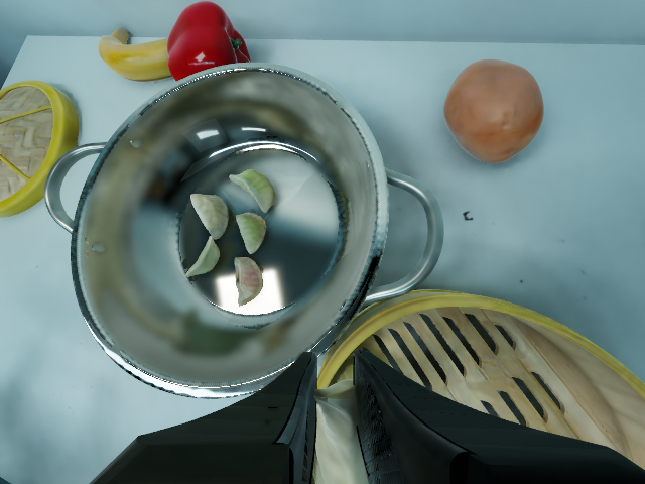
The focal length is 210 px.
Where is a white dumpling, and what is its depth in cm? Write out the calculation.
Pixel: (213, 211)
Edges: (203, 194), (224, 231)
Span in pixels = √((224 − 203)² + (231 − 194)²) = 43 px
True span ≈ 4.7 cm
Distance from the camera = focal length × true span / span in pixels = 210 × 4.7 / 43 = 23.0 cm
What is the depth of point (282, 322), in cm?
20.7
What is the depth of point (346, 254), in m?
0.21
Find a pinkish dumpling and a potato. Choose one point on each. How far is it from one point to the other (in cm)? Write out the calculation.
Pinkish dumpling: pixel (245, 272), depth ≈ 21.5 cm
Potato: pixel (476, 103), depth ≈ 17.2 cm
Difference in the image plane ≈ 25.2 cm
Depth difference = 21.5 − 17.2 = 4.3 cm
Distance = √(difference in the image plane² + depth difference²) = √(25.2² + 4.3²) = 25.6 cm
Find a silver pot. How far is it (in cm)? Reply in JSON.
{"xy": [169, 318], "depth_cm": 20.9}
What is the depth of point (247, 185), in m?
0.21
